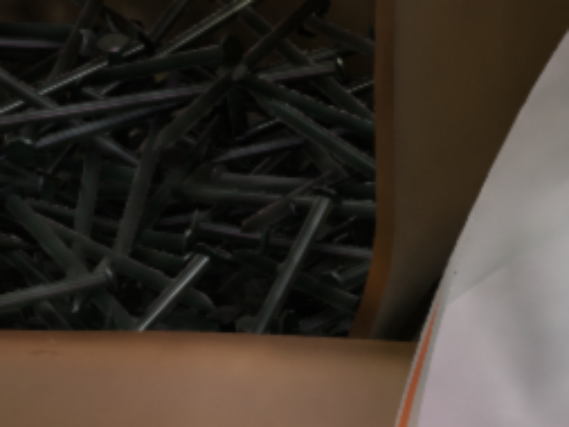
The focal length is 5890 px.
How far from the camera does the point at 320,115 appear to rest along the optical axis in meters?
1.15

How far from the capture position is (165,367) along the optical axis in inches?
37.05

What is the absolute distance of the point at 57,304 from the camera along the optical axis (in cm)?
113.9

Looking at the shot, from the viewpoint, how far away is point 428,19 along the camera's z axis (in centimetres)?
92.9

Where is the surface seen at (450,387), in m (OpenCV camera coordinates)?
(0.016, 0.017, 0.559)

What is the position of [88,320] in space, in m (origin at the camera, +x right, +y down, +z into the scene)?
(-0.037, 0.020, 1.125)

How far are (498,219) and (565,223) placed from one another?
0.01 metres

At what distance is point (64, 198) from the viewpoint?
1164 mm

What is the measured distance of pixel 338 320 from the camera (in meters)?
1.11

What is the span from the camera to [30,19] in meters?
1.24

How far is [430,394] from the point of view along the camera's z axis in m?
0.56

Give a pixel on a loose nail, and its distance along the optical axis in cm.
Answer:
(10,246), 113.5 cm
